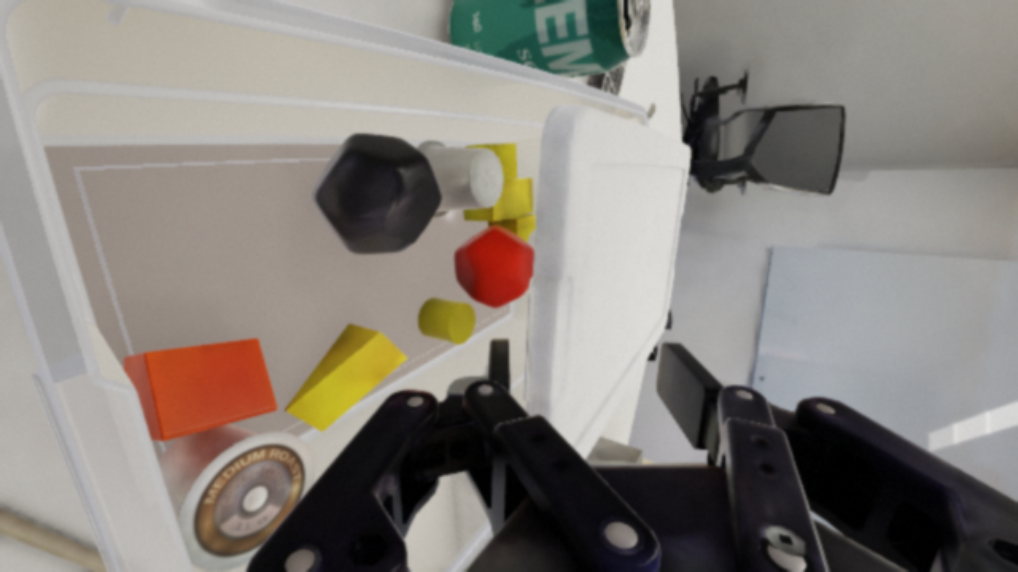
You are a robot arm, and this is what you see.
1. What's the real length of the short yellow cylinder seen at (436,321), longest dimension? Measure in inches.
About 1.6 in.
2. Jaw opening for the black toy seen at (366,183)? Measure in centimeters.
About 5.6 cm.
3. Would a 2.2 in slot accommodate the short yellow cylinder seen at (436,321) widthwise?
Yes.
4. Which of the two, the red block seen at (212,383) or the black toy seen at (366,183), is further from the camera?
The black toy.
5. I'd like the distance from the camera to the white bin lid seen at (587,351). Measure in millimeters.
About 237 mm.
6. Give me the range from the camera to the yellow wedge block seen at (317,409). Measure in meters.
About 0.230 m.
